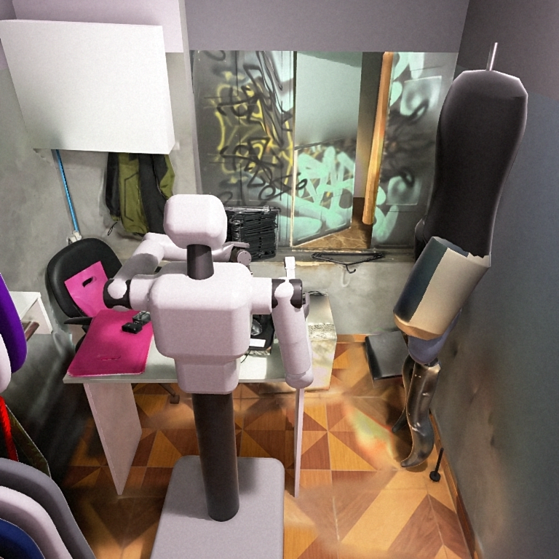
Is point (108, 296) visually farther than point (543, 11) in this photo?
No

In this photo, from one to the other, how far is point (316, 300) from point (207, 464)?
1.24 m

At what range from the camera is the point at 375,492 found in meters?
2.04

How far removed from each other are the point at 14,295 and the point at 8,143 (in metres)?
0.76

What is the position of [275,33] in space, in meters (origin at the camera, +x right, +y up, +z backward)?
(-0.018, 1.126, -2.016)

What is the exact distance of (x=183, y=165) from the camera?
7.271ft

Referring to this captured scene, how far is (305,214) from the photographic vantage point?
2.57m

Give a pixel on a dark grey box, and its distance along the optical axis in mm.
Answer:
(381,359), 2610 mm

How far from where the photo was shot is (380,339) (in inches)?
108.59

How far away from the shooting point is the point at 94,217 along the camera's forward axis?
7.753ft

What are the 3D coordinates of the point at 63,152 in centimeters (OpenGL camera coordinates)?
(-107.2, 63.1, -218.3)

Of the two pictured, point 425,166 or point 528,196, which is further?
point 425,166

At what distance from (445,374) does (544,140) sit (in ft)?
3.92

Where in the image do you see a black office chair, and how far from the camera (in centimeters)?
(57, 277), 210.9 centimeters

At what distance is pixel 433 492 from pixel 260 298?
149.7 centimetres

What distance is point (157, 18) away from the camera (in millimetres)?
1877

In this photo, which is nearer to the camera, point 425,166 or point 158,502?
point 158,502

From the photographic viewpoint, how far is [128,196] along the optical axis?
87.60 inches

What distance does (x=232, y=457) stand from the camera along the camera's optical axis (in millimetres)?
1521

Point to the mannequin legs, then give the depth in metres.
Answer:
[464,160], 1.335 metres

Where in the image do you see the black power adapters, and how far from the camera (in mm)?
(139, 320), 1784 mm
